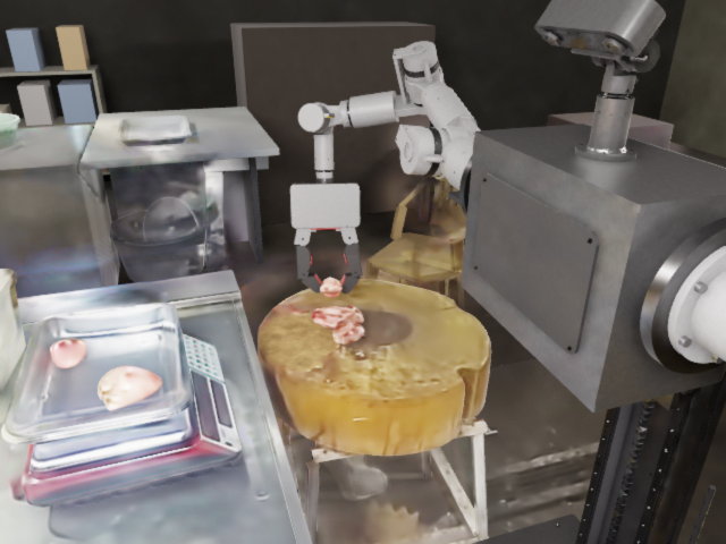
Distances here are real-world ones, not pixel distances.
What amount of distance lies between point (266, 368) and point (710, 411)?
90.8 centimetres

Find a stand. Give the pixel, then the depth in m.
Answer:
(477, 439), 1.394 m

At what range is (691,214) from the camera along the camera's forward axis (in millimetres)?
554

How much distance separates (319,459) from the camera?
1297mm

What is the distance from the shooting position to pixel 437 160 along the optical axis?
3.299 feet

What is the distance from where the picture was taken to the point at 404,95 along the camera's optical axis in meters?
1.325

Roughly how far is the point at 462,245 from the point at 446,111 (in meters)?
1.677

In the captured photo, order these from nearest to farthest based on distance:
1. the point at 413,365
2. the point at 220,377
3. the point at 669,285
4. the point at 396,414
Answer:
the point at 669,285, the point at 220,377, the point at 396,414, the point at 413,365

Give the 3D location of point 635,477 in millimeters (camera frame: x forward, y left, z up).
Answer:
(1009, -474, -358)

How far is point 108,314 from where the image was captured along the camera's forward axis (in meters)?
1.141

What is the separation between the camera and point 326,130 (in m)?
1.418

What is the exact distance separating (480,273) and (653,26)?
0.381 metres

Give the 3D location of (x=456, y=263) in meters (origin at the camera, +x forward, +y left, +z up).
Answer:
(2.780, -0.448, 0.041)

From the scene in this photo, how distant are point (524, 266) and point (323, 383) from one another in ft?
2.239

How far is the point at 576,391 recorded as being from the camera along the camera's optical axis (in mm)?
657

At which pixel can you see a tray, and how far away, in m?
(40, 400), 0.940 m

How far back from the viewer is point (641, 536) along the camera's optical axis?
0.962 m

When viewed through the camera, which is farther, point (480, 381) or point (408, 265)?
point (408, 265)

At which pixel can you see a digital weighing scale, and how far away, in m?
(83, 467), 0.840 m

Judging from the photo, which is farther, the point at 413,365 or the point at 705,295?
the point at 413,365
